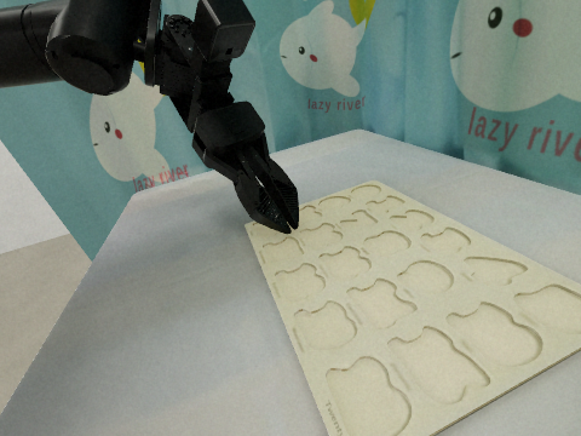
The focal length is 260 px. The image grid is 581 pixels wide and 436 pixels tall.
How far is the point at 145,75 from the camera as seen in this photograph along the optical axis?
310mm

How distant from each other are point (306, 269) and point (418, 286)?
10.6cm

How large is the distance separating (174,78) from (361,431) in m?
0.398

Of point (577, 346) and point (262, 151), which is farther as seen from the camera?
point (262, 151)

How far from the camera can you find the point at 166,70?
319 mm

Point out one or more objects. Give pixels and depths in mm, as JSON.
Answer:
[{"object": "puzzle board", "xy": [387, 360], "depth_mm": 184}]

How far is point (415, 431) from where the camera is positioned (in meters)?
0.148

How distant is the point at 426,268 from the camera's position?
0.252m

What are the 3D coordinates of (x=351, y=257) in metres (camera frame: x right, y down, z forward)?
(0.065, 0.042, 0.284)

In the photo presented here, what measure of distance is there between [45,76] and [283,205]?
12.58 inches

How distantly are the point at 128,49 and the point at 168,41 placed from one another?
0.165 feet

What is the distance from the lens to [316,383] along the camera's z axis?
0.179 metres

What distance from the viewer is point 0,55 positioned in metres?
0.276

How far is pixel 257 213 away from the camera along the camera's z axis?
31.5 cm

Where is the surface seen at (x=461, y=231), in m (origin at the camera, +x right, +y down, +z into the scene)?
(0.181, 0.014, 0.282)

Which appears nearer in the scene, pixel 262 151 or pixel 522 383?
pixel 522 383

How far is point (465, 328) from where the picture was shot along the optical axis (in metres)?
0.196

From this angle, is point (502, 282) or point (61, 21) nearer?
point (502, 282)
